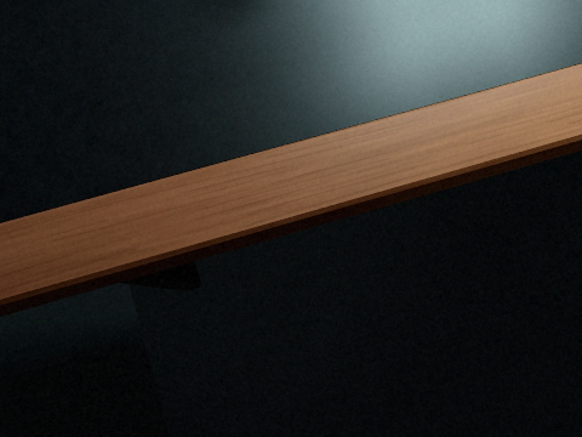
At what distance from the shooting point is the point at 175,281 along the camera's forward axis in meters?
0.714

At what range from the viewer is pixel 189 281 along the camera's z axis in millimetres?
823

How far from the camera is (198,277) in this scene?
0.920 metres

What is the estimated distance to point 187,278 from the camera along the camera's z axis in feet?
2.649

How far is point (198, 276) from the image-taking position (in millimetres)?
924
